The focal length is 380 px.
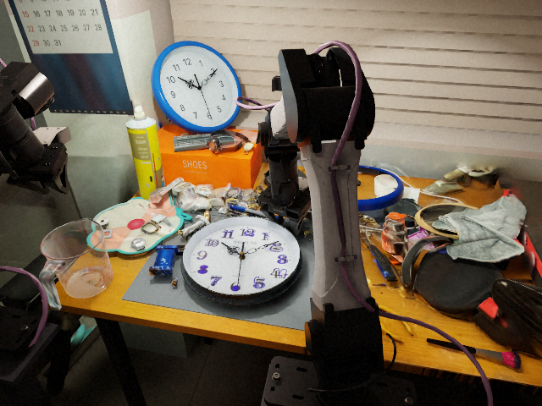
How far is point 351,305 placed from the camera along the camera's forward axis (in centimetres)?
44.6

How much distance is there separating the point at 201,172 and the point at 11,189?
911mm

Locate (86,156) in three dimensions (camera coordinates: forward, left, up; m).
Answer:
(1.091, 0.523, 0.133)

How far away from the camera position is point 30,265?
981mm

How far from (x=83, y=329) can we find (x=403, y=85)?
1518 millimetres

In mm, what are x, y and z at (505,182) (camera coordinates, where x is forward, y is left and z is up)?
(971, -592, 52)

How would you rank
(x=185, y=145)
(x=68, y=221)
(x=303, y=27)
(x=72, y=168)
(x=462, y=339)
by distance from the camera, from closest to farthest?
1. (x=462, y=339)
2. (x=185, y=145)
3. (x=303, y=27)
4. (x=72, y=168)
5. (x=68, y=221)

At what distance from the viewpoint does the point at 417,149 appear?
1.04 metres

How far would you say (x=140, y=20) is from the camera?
93.7cm

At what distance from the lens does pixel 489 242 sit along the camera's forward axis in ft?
2.46

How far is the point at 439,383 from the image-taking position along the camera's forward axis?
58.92 inches

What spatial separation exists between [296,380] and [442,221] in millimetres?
491

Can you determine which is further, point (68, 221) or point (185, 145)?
point (68, 221)

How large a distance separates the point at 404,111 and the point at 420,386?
3.492 ft

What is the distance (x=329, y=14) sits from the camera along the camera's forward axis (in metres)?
1.01

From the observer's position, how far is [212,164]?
0.96 meters

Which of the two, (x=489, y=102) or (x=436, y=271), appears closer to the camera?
(x=436, y=271)
